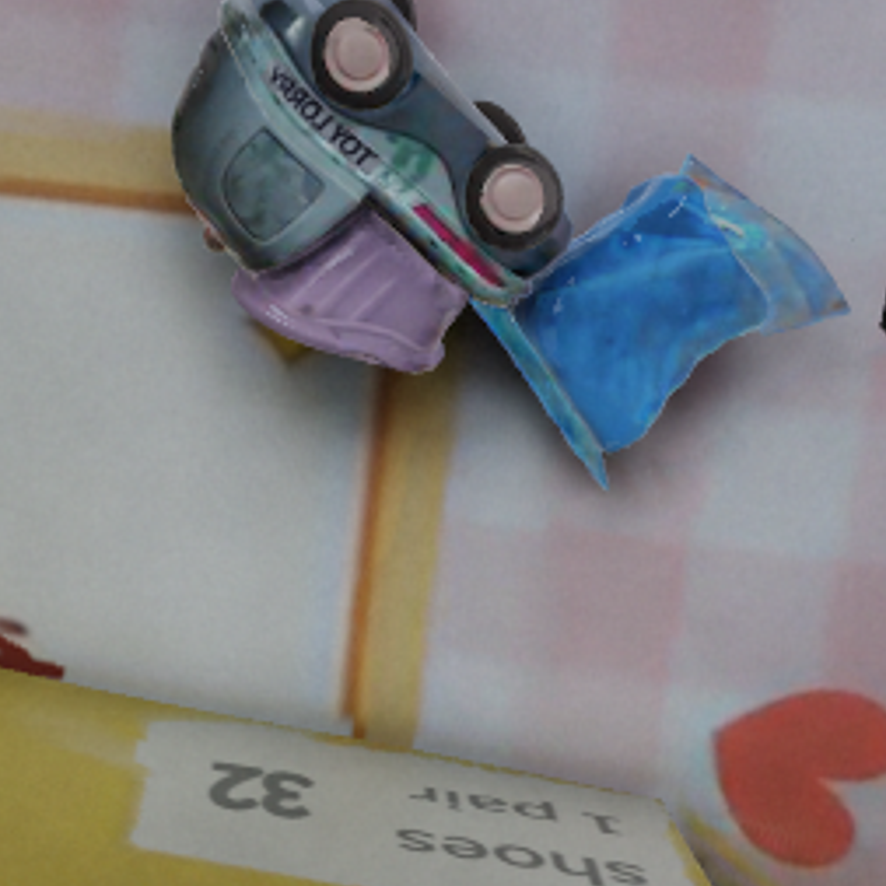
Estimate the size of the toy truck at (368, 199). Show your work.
True span ≈ 5.4 cm
Opposite edges: (220, 12), (458, 312)
Span in the image = √((458 − 220)² + (312 − 12)²) = 383 px
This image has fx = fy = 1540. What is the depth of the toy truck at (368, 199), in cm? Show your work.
Distance = focal length × true span / span in the image = 1540 × 5.4 / 383 = 21.7 cm
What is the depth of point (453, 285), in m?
0.22
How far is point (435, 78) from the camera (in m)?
0.21
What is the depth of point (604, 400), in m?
0.24
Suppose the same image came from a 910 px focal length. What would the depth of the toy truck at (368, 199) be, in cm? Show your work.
Distance = focal length × true span / span in the image = 910 × 5.4 / 383 = 12.8 cm
